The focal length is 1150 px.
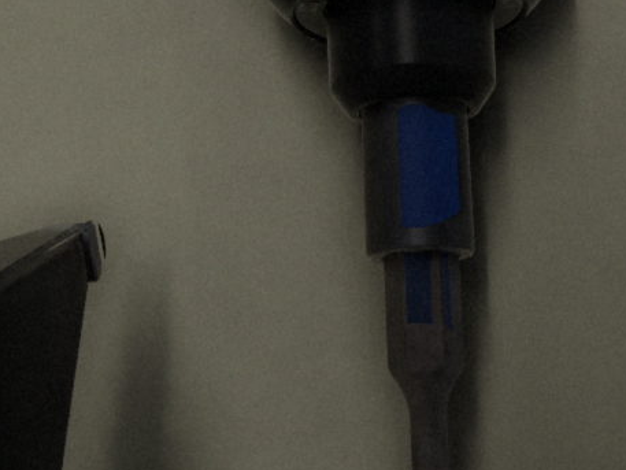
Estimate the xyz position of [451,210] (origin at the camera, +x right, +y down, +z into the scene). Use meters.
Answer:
(0.013, -0.002, 0.106)

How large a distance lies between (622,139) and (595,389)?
28 mm

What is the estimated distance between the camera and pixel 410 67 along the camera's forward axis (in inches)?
4.12

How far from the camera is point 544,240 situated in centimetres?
12.6

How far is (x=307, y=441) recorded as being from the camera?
0.123 meters

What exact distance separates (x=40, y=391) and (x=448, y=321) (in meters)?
0.036

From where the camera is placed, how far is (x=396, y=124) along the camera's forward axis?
10.7 centimetres

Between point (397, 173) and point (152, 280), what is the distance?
3.4cm

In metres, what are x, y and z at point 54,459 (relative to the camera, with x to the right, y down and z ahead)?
(-0.020, 0.018, 0.095)

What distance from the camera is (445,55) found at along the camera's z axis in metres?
0.105

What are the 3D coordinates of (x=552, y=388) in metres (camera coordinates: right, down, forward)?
(0.026, 0.016, 0.123)

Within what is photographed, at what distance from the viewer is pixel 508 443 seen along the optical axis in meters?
0.122

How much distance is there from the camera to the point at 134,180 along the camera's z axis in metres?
0.128

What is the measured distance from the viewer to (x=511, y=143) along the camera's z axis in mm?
127

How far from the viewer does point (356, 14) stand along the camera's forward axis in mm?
107
